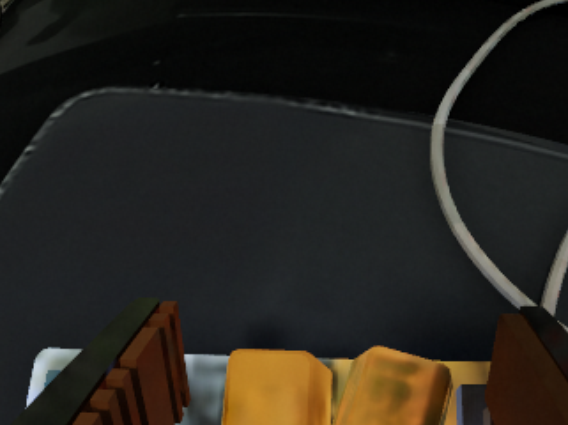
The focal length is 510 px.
The camera sees the spot at pixel [7, 278] at a depth of 130mm.
The 3D distance between the white keyboard cable at [560, 268] and the spot at pixel [7, 278] comes to 145mm.
The distance between the lens and the spot at pixel [87, 167] is 154mm.
